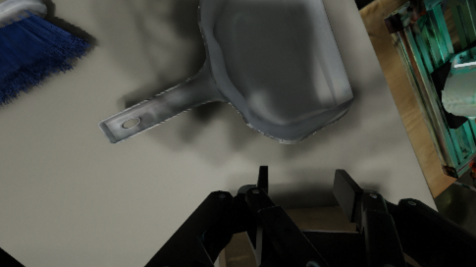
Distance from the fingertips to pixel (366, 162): 276 mm.
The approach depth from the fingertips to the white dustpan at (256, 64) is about 168 mm.
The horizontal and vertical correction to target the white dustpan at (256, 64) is 42 mm to the left and 98 mm up.
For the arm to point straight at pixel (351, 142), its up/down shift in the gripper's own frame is 36 mm down.
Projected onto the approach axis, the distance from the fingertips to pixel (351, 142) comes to 205 mm.
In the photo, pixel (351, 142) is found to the right of the gripper.
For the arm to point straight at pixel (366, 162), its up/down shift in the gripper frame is 76 mm down.
